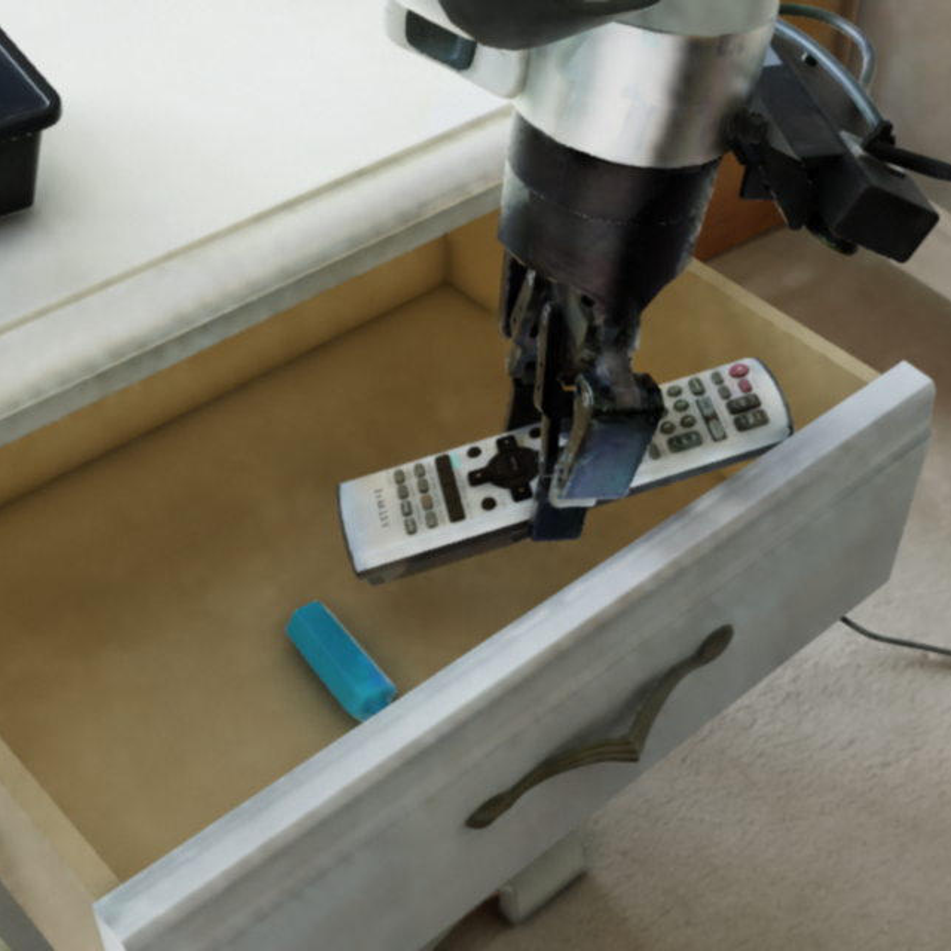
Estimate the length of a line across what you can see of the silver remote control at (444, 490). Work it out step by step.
True size: about 4.8 cm
Opposite edges: (433, 454), (465, 558)
Size in pixels = sqrt((465 - 433)^2 + (558 - 454)^2) = 109 px
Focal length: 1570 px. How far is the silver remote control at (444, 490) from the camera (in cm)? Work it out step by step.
Depth = focal length * true size / size in pixels = 1570 * 4.8 / 109 = 69.1 cm
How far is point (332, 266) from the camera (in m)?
0.679
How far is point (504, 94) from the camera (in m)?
0.526
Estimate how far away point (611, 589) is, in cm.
56.8
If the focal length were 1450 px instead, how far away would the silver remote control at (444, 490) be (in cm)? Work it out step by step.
Depth = focal length * true size / size in pixels = 1450 * 4.8 / 109 = 63.9 cm
